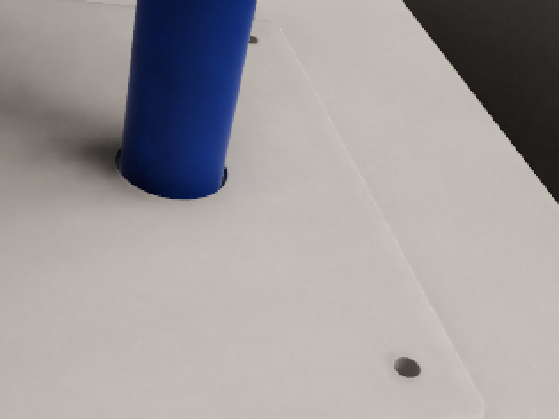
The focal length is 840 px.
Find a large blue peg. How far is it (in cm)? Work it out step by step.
Pixel: (180, 63)
Edge pixels: (133, 34), (248, 45)
Size in the image = sqrt((248 - 133)^2 + (45 - 34)^2) = 116 px
Real size: about 1.6 cm
Distance = focal length * real size / size in the image = 840 * 1.6 / 116 = 11.6 cm
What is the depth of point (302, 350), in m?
0.11
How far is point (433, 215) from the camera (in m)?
0.16
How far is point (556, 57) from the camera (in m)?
0.25
